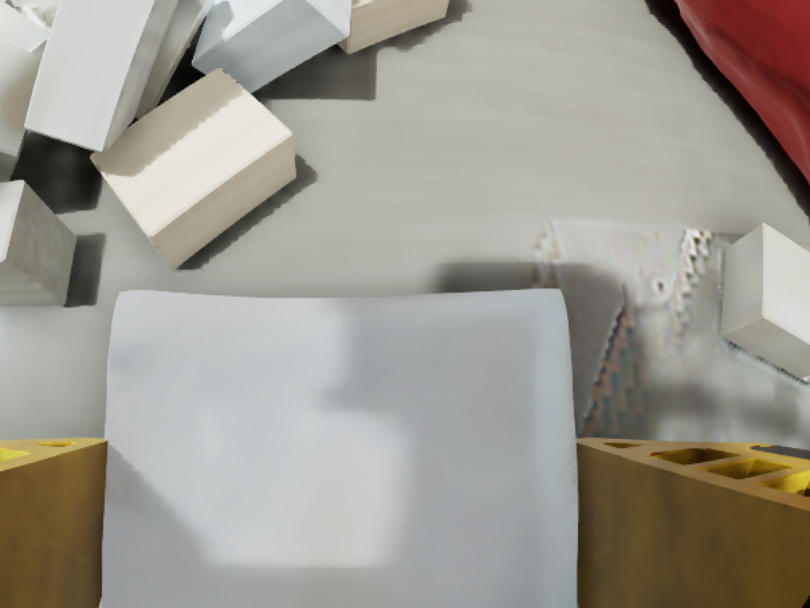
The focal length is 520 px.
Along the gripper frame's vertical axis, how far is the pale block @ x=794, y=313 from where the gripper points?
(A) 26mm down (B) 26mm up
(B) 26mm up
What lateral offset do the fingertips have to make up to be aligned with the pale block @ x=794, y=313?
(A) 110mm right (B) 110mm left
(A) 110mm right
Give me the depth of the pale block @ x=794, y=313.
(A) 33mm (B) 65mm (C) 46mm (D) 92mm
(D) 92mm
